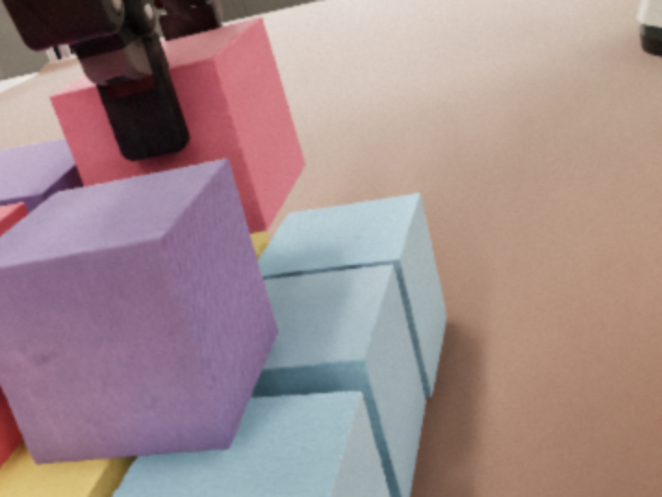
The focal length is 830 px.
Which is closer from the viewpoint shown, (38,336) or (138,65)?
(38,336)

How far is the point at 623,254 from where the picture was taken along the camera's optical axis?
38.5cm

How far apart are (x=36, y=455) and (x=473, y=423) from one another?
151mm

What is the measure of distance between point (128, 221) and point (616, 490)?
0.543ft

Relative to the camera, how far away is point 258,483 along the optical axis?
7.94 inches

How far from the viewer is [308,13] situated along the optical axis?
1300mm

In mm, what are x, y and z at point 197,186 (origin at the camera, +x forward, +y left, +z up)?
(227, 37, 17)

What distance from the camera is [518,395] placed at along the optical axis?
31.0 centimetres

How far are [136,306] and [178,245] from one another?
1.8 centimetres

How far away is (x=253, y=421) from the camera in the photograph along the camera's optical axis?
22.6cm

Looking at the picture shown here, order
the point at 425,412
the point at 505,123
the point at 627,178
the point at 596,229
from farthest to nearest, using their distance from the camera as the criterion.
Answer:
the point at 505,123
the point at 627,178
the point at 596,229
the point at 425,412

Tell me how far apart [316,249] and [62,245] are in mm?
130

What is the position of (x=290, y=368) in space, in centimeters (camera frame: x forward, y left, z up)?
(24.9, 1.2, -3.6)

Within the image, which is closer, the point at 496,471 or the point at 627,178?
the point at 496,471

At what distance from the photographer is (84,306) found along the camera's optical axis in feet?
0.673

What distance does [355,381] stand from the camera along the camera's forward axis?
0.809 ft

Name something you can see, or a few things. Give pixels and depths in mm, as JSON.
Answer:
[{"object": "light blue block", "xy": [347, 229], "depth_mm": 333}, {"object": "purple block", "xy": [95, 288], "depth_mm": 202}]

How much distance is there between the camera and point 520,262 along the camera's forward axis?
1.318ft
